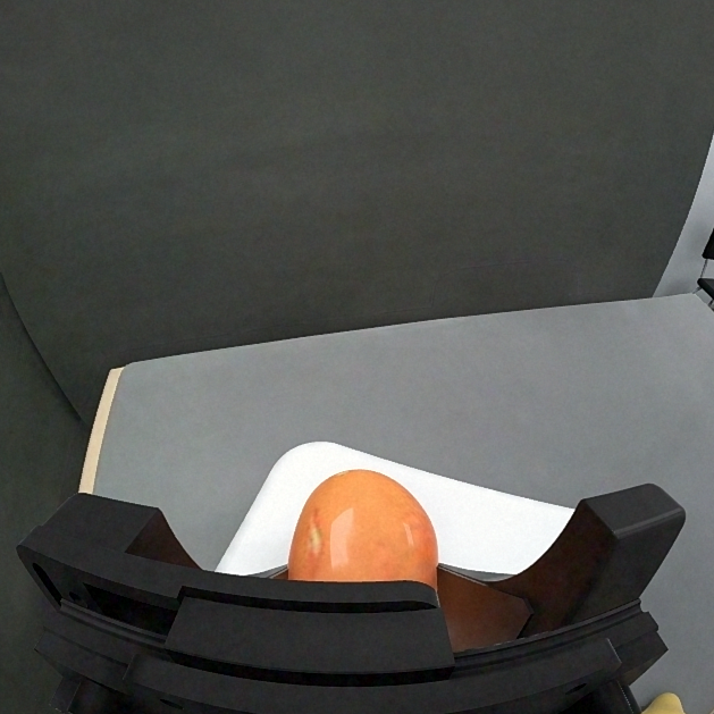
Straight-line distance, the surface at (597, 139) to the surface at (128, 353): 98 centimeters.
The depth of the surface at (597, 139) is 46 centimeters.
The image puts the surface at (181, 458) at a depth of 31 centimeters.
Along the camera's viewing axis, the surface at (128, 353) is 59 centimeters out.
